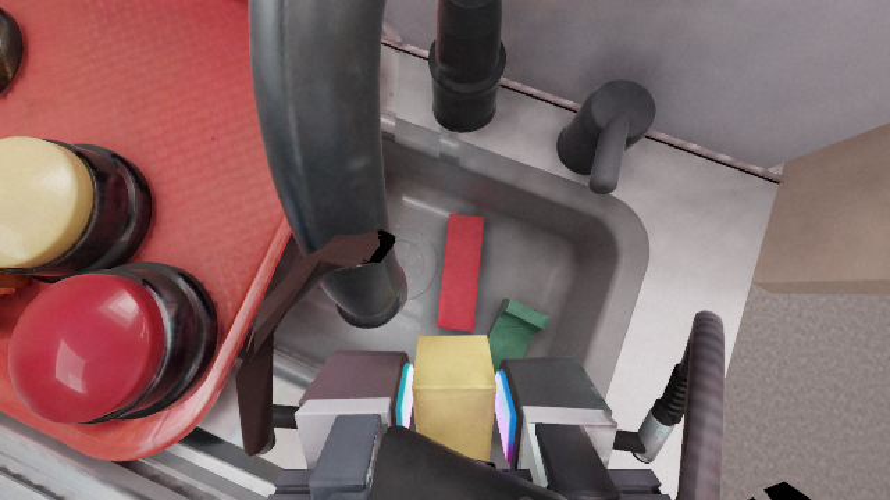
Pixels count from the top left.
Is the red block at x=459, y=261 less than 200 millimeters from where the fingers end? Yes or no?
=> yes
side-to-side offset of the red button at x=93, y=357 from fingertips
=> Maybe 16.6 centimeters to the left.
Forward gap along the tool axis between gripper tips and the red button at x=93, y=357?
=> Roughly 1.4 centimeters ahead of the tips.
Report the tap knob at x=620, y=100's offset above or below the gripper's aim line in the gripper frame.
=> Go 10.6 centimeters up.
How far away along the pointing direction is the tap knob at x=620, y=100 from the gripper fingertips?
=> It's 6.5 centimeters.
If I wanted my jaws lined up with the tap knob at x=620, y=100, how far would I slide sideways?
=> 8.5 centimeters to the right.
